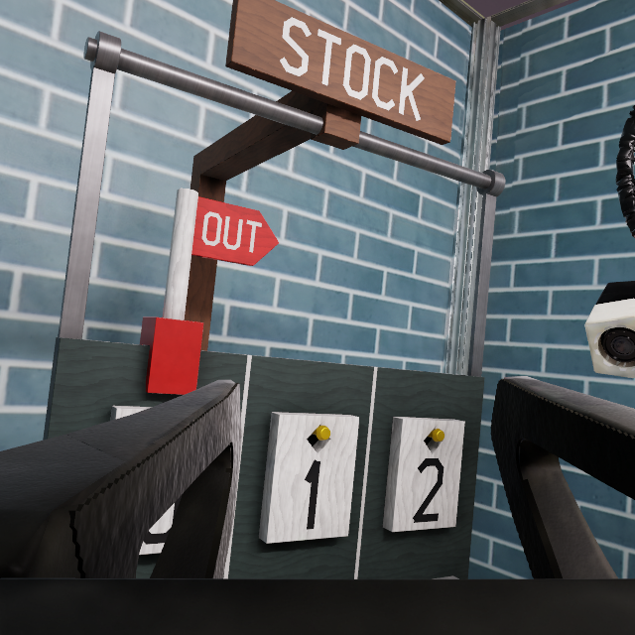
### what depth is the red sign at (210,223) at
30.9cm

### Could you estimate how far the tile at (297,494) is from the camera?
32.0cm

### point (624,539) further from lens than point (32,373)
Yep

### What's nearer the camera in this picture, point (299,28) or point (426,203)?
Point (299,28)

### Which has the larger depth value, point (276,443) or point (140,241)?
Point (140,241)

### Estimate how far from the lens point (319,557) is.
34.0cm

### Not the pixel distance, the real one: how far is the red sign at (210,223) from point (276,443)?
11.9cm

